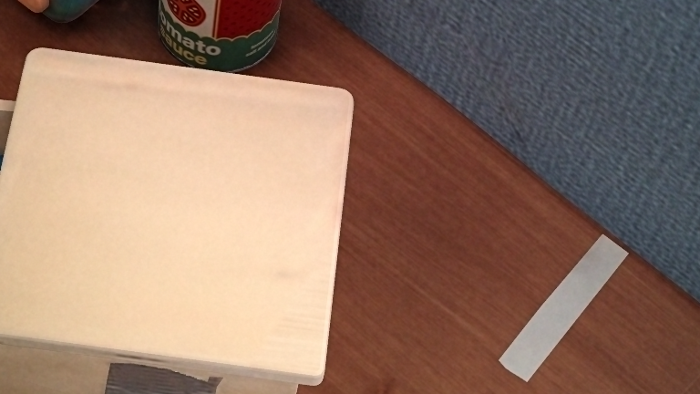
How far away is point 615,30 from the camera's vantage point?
0.990 m

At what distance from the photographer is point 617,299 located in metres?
1.063

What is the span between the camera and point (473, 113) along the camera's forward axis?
1112 mm

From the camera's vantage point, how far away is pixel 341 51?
1.128m

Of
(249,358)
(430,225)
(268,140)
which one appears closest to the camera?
(249,358)

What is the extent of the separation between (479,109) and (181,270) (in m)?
0.237

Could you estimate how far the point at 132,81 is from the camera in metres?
0.979

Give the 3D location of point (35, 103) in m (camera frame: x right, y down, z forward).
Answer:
(-0.139, -0.041, 0.966)

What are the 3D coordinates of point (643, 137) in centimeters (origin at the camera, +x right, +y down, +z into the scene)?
(13.8, -2.8, 102.4)

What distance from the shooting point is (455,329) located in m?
1.044

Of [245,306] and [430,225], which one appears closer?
[245,306]

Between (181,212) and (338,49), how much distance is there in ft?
0.700

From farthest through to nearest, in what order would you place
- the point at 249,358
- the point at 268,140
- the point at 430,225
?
the point at 430,225 → the point at 268,140 → the point at 249,358

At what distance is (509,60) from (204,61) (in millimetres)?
157

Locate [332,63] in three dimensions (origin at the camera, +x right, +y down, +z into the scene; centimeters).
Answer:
(-0.9, -6.9, 112.3)

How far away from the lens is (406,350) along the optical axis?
40.74 inches

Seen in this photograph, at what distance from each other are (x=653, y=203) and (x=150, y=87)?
0.826ft

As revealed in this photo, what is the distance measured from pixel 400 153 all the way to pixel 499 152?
51 mm

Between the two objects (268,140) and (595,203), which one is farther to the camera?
(595,203)

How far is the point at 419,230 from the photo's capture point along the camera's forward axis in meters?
1.073

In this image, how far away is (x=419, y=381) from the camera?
1026 millimetres

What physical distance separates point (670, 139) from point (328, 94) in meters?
0.161
